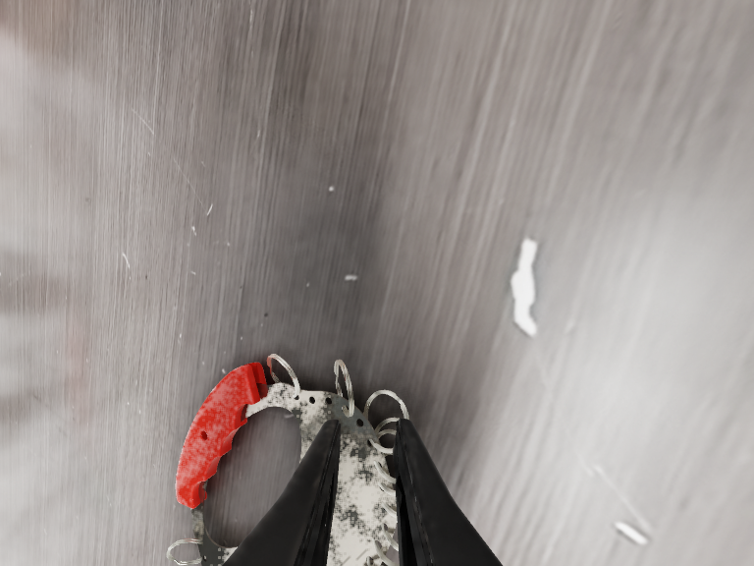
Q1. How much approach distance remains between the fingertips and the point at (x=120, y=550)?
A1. 5.2 cm

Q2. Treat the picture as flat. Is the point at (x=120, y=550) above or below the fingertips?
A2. Below

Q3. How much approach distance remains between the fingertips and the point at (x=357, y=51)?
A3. 8.0 cm

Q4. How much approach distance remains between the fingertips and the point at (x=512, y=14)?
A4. 5.7 cm

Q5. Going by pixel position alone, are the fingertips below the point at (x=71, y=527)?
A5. No

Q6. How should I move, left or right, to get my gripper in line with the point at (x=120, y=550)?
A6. Left

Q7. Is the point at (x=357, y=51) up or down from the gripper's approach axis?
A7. Up

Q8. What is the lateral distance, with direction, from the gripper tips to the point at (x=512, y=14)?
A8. Right 5.2 cm

